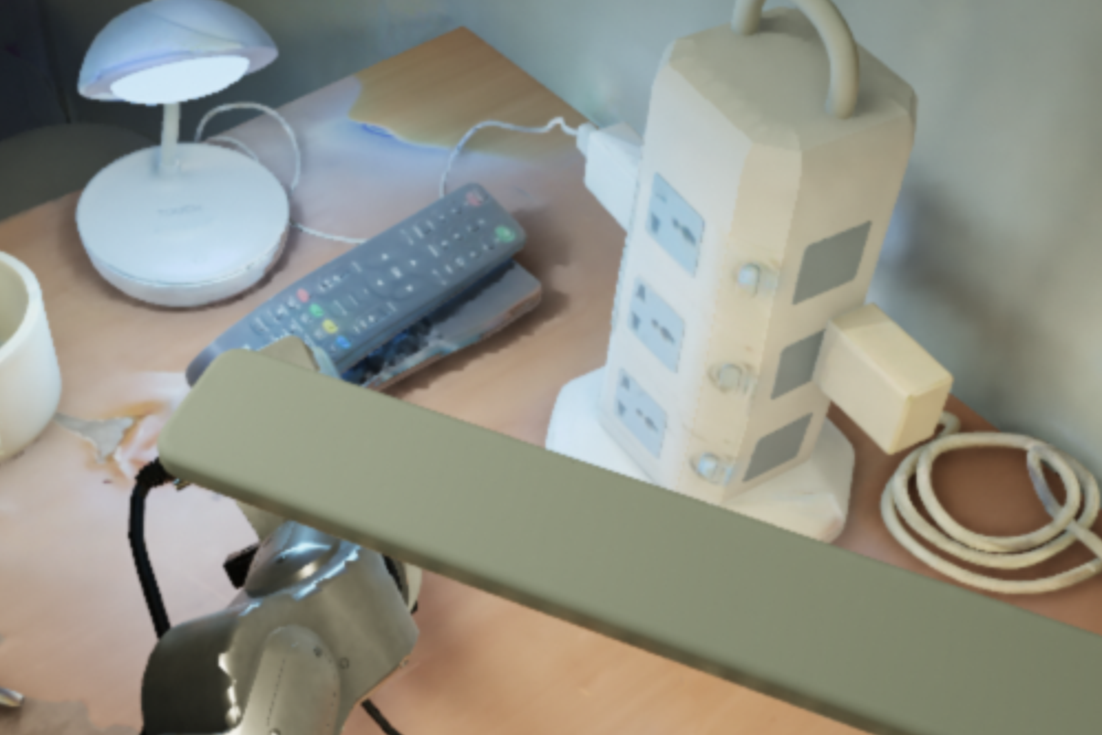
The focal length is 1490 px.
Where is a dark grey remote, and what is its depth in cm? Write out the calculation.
Location: (380, 299)
Edge pixels: (326, 262), (381, 345)
Size in the image = √((381 - 326)² + (345 - 262)²) = 100 px
True size ≈ 5.4 cm
Depth = focal length · true size / size in the image = 1490 · 5.4 / 100 = 80.5 cm
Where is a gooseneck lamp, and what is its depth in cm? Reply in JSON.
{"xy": [155, 217], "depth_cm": 84.9}
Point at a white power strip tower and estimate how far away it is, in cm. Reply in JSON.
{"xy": [767, 279], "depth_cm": 60.0}
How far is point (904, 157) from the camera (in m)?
0.59
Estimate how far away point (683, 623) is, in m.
0.32
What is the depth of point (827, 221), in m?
0.59
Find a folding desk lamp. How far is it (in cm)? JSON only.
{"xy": [630, 557], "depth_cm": 33.1}
